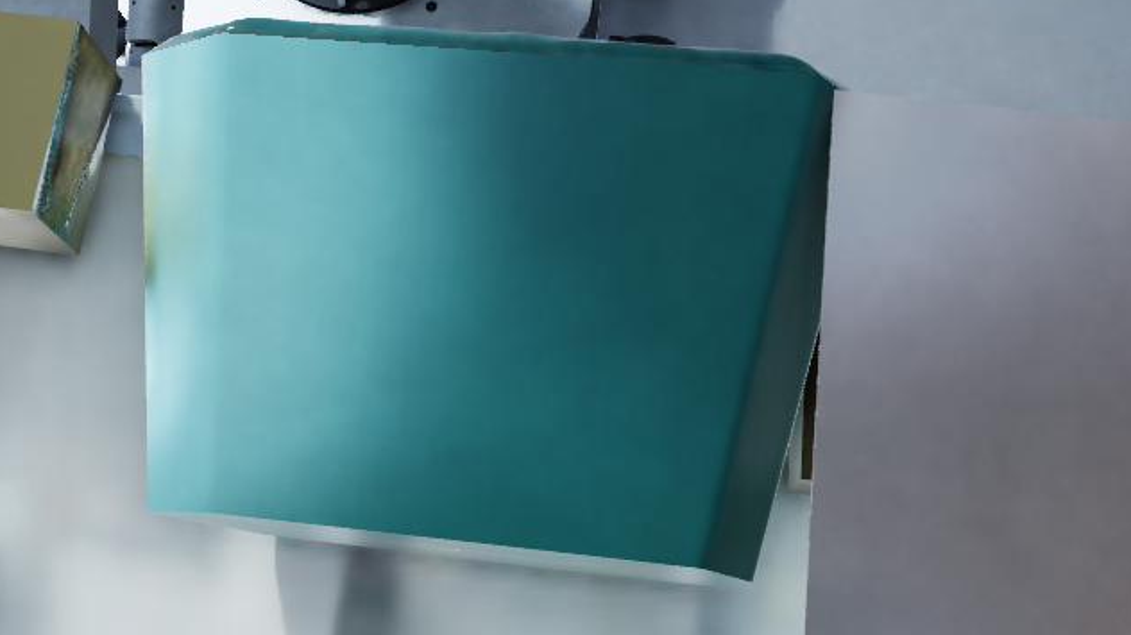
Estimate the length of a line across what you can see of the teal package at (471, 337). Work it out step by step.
True size ≈ 21.5 cm
Opposite edges: (452, 555), (500, 32)
Size in the image = √((500 - 452)² + (555 - 32)²) = 525 px
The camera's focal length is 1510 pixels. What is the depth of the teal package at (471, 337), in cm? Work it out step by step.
Distance = focal length × true size / size in the image = 1510 × 21.5 / 525 = 61.8 cm
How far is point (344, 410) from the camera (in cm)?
60.2
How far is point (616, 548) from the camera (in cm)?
58.2
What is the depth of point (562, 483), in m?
0.588
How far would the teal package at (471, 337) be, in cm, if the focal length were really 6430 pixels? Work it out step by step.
Distance = focal length × true size / size in the image = 6430 × 21.5 / 525 = 263.3 cm
